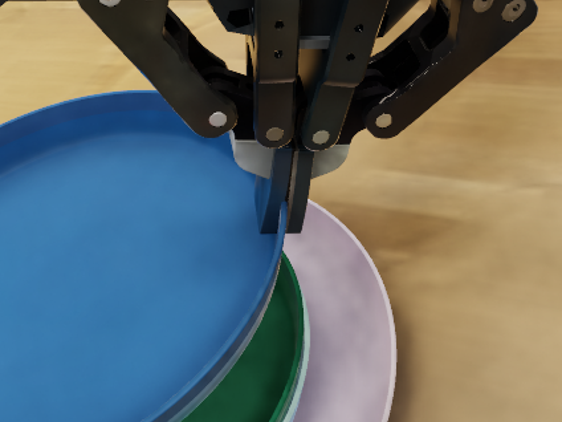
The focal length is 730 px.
Which of the point at (149,293) and the point at (290,105) is the camera farther from? Answer: point at (149,293)
Hey, which is nearer the camera, the point at (86,207) or the point at (265,211)? Answer: point at (265,211)
Which one's nearer, the point at (313,136) or the point at (351,8)? Answer: point at (351,8)
What is the distance between the camera and the point at (389,390)? Use cm. Digits only. Answer: 26.7
How far is it from the point at (149,293) over to the point at (389,390)? Use cm. Digits only. Answer: 9.4
Taking depth into account, what's the distance between the point at (290,105) and the point at (313,136)? Use cm. Digits only. Answer: 1.3
